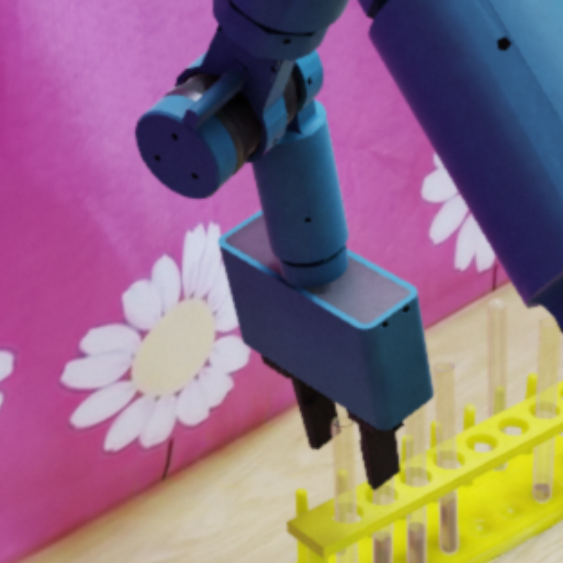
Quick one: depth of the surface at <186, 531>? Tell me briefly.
Depth: 136.2 cm.
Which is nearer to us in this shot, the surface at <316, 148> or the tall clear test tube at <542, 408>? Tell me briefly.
Closer: the surface at <316, 148>
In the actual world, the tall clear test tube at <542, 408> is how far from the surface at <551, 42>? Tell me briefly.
Roughly 70.8 cm.
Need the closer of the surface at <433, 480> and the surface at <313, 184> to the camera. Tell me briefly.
The nearer one is the surface at <313, 184>.
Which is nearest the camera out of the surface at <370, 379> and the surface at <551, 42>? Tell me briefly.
That's the surface at <551, 42>.
